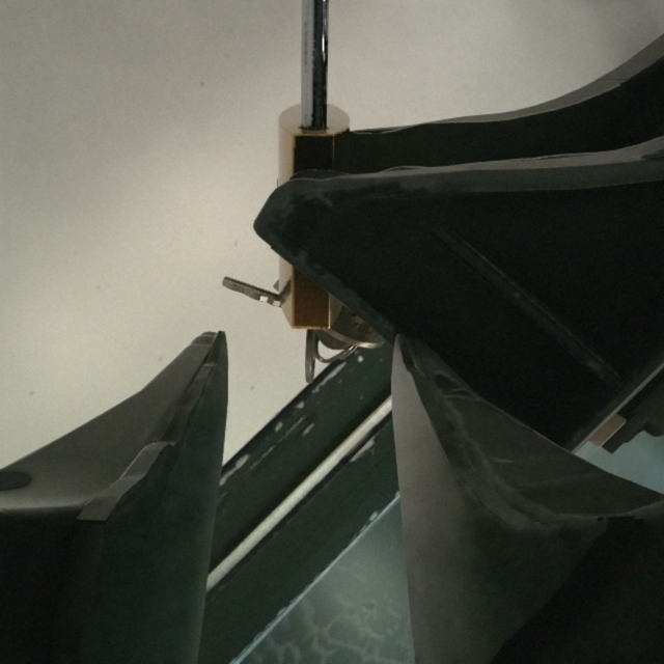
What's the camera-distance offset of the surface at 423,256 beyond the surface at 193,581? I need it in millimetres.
roughly 44 millimeters
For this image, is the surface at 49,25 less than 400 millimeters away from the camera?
yes
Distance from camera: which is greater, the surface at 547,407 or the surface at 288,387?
the surface at 288,387
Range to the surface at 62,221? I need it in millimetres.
roughly 344 millimeters
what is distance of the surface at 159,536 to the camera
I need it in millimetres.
roughly 85 millimeters
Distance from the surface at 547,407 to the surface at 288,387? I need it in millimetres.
roughly 294 millimeters
